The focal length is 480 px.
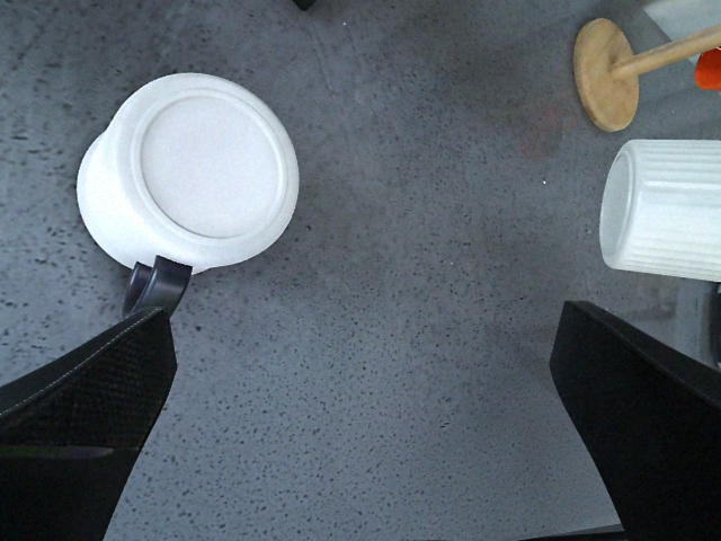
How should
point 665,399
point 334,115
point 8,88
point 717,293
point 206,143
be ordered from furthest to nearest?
point 717,293
point 334,115
point 8,88
point 206,143
point 665,399

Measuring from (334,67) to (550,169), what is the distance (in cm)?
27.4

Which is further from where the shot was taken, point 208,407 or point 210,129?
point 208,407

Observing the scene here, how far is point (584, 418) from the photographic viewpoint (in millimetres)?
108

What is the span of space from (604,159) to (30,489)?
2.065ft

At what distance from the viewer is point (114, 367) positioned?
9.8 centimetres

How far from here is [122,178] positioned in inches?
7.51

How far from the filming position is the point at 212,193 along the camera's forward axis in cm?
21.3

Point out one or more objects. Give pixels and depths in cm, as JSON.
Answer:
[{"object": "white cup", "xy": [189, 187], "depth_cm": 20.7}, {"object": "wooden cup tree", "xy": [599, 61], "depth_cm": 55.0}]

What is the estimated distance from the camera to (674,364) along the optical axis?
84 mm

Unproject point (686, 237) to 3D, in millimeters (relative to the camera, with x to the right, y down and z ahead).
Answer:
(168, -17, 245)

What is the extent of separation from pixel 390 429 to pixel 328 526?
0.081 metres

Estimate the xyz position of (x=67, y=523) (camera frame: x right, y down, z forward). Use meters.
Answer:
(-0.052, 0.045, 0.084)

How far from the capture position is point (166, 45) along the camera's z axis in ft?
0.930

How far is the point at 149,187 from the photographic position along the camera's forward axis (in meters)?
0.198

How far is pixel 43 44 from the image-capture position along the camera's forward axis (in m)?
0.248

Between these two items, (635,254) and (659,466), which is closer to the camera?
(659,466)

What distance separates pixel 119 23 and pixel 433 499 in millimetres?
403
